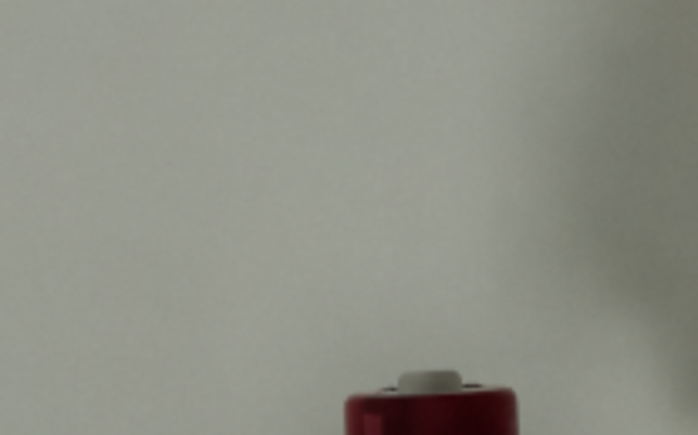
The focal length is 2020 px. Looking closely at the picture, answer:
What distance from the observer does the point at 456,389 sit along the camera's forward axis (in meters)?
0.115

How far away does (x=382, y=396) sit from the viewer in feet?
0.369

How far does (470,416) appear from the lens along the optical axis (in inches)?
4.37

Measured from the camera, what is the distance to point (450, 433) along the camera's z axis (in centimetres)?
11.1

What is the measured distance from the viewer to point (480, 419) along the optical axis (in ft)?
0.365

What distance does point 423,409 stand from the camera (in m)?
0.111

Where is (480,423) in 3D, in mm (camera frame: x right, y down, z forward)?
(7, 11, 111)

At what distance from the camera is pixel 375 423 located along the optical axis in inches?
4.40

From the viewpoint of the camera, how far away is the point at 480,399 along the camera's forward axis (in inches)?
4.39

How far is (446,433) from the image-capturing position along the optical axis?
0.111 meters
